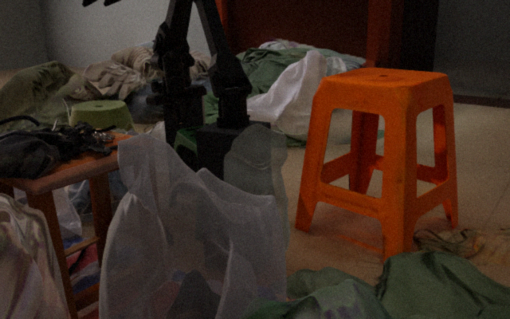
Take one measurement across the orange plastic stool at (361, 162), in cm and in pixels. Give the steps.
Actual size ≈ 45.7 cm
Opposite edges: (304, 158), (456, 170)
Size in the image = sqrt((456 - 304)^2 + (170 - 158)^2) = 152 px
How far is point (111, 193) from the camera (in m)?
1.655
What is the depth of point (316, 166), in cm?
145.6
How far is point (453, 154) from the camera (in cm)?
147.4
